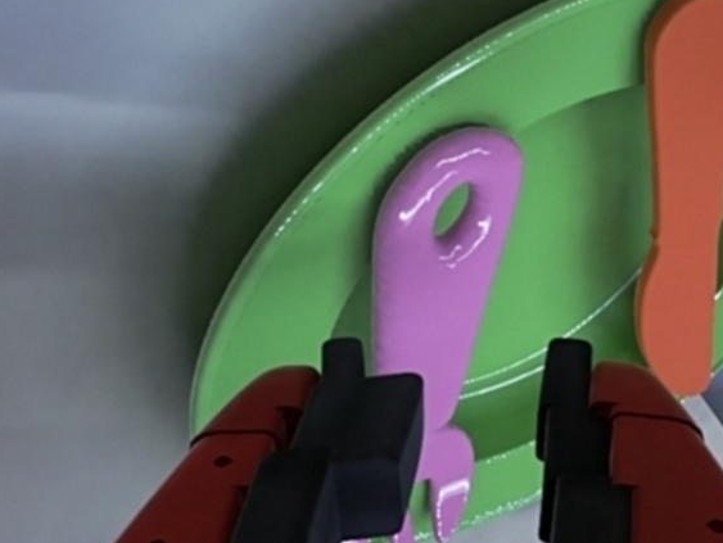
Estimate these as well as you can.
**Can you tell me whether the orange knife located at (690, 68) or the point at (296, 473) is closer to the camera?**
The point at (296, 473) is the nearer one.

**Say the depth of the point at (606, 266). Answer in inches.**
The depth is 7.2 in.

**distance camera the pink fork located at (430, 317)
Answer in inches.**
5.2 in or so.

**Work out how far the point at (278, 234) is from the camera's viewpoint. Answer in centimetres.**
I'd estimate 11.4 cm.

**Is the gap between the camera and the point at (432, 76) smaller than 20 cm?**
yep

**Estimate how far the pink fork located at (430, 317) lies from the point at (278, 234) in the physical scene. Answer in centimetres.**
They're about 2.9 cm apart.

